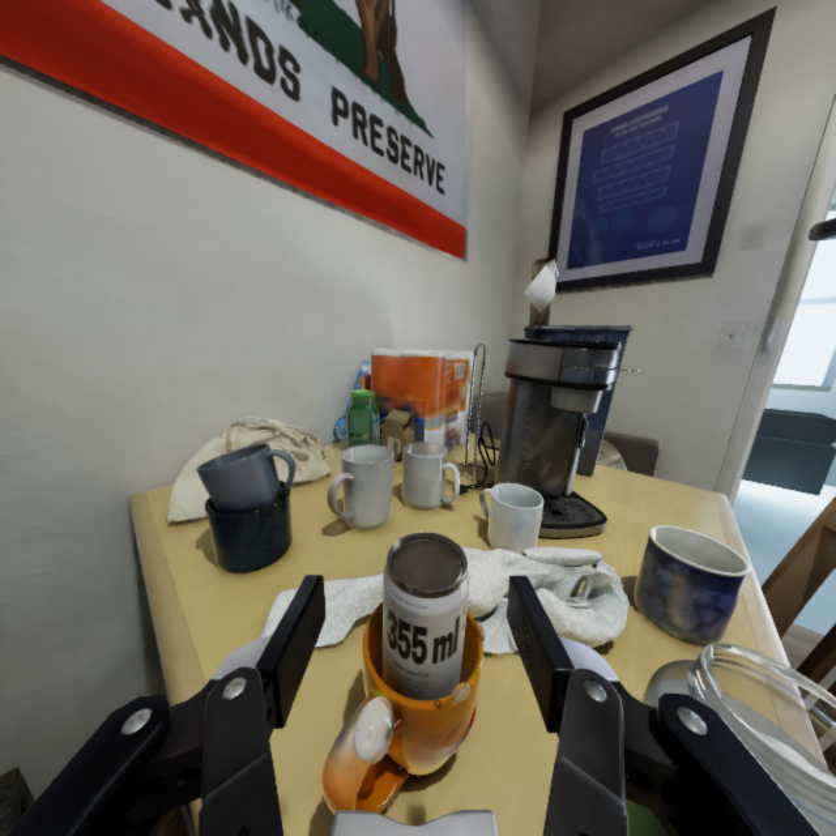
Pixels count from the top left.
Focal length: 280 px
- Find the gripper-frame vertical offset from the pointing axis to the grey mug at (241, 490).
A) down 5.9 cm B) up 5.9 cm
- A
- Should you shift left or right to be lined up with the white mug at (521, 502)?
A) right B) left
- A
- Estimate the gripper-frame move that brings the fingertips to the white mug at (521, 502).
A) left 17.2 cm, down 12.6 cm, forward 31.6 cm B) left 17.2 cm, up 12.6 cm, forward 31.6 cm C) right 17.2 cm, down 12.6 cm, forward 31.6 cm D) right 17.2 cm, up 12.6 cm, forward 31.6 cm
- C
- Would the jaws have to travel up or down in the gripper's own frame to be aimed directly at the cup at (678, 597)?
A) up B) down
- B
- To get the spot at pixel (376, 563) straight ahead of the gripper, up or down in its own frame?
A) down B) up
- A
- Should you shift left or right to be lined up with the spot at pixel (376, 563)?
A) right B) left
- B
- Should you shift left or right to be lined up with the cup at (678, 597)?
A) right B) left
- A
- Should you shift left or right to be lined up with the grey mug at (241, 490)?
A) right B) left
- B
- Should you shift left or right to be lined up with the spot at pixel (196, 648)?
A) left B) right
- A
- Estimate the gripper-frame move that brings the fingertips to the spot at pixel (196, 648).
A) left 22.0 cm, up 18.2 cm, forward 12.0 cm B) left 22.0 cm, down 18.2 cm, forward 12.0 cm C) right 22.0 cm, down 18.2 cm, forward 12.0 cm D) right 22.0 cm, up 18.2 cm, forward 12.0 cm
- B
